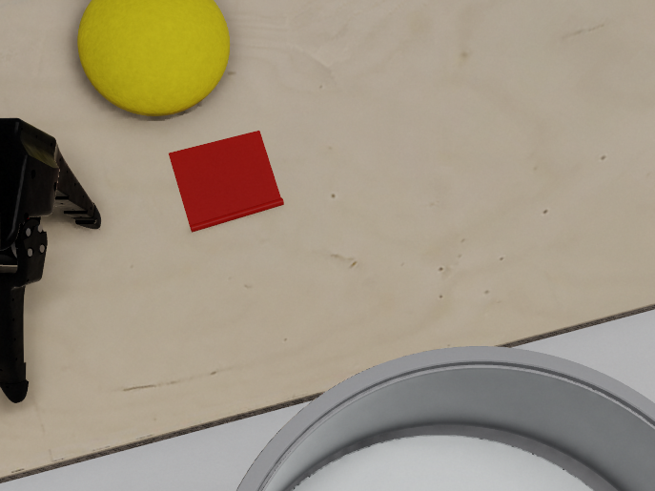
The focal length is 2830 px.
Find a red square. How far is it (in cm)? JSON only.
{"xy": [225, 180], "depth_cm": 143.8}
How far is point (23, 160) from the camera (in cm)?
133.2
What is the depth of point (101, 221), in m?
1.427
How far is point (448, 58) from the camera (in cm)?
146.8
